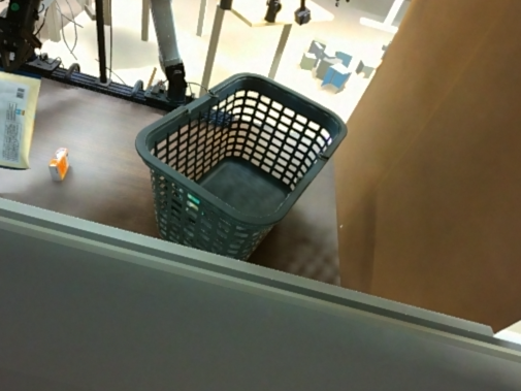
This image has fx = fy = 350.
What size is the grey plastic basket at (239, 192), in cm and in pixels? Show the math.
True size ~ 46.2 cm
Opposite edges: (162, 238), (281, 84)
Size in pixels = sqrt((281 - 162)**2 + (238 - 84)**2) = 195 px
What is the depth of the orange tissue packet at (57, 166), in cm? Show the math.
True size ~ 8.1 cm
Opposite edges: (52, 178), (66, 149)
Size in pixels = sqrt((66 - 52)**2 + (178 - 149)**2) = 32 px
Distance = focal length * true size / size in pixels = 350 * 8.1 / 32 = 88.6 cm
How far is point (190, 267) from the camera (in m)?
0.380
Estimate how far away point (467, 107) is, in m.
0.563
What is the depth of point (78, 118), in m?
1.054
